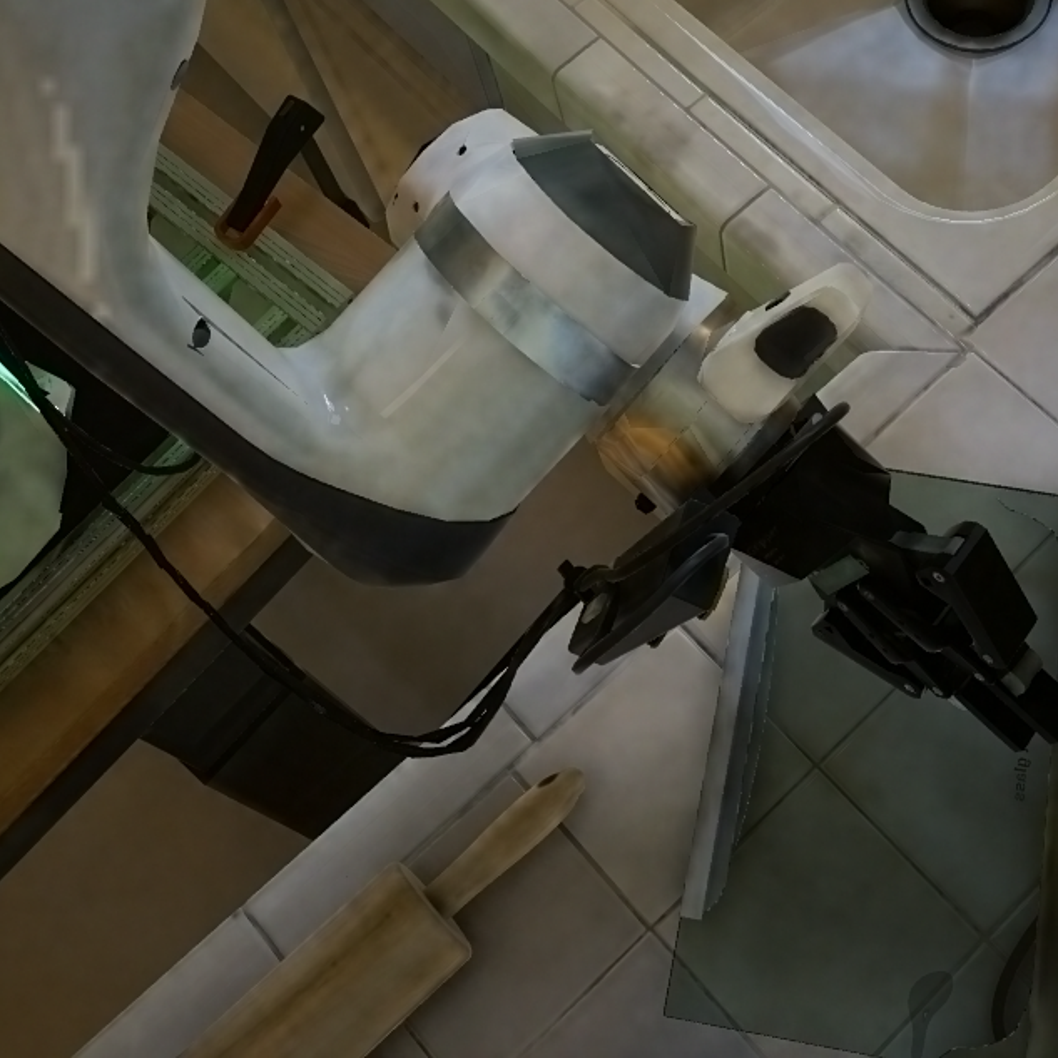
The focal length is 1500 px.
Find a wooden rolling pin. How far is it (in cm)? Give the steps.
Location: (390, 945)
Edge pixels: (357, 891), (442, 984)
Span in the image = sqrt((442 - 357)**2 + (984 - 891)**2) = 126 px
Physical span ~ 5.7 cm
Depth = focal length * physical span / span in the image = 1500 * 5.7 / 126 = 67.9 cm
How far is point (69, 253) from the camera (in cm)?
41.6
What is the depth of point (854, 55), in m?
1.174
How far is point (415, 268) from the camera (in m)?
0.526
